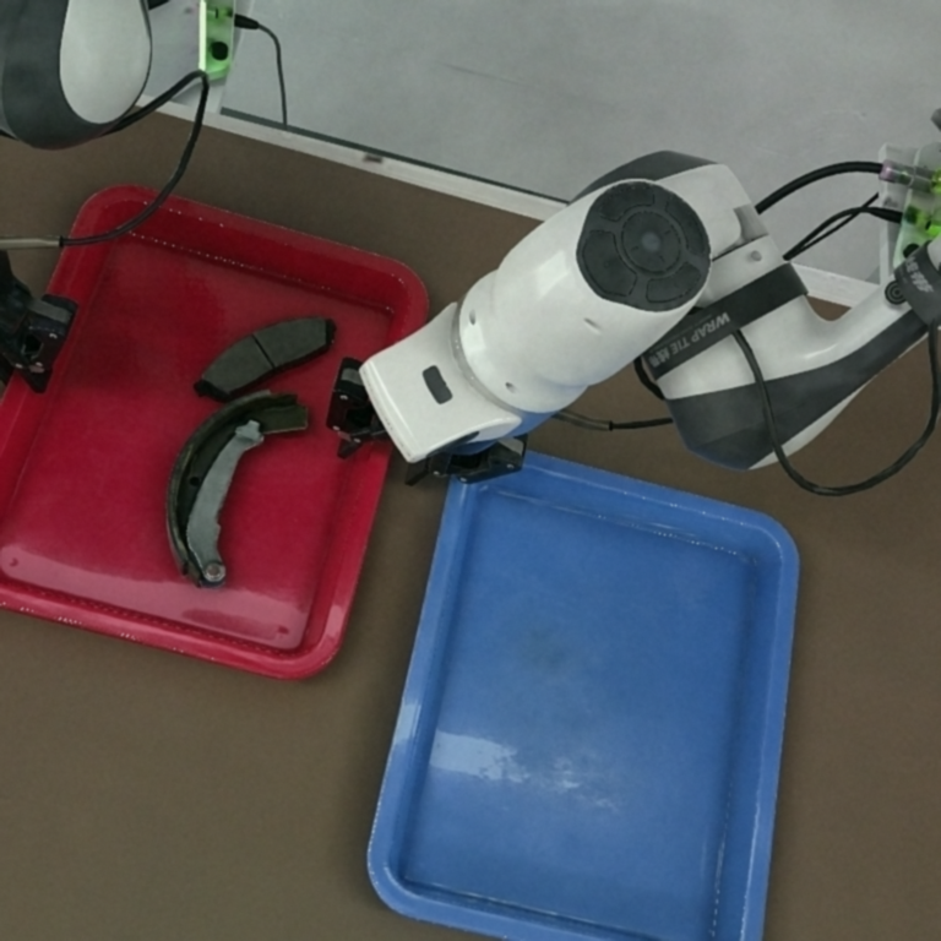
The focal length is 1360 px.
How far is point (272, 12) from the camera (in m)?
1.791
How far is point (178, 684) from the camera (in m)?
0.904
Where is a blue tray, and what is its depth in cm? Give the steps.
Pixel: (610, 652)
Edge pixels: (408, 671), (780, 754)
Size in pixels = √((780 - 408)² + (754 - 671)²) = 381 px
Real size ≈ 26.2 cm
Distance = focal length · real size / size in pixels = 1360 · 26.2 / 381 = 93.5 cm
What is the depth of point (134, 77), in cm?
69.9
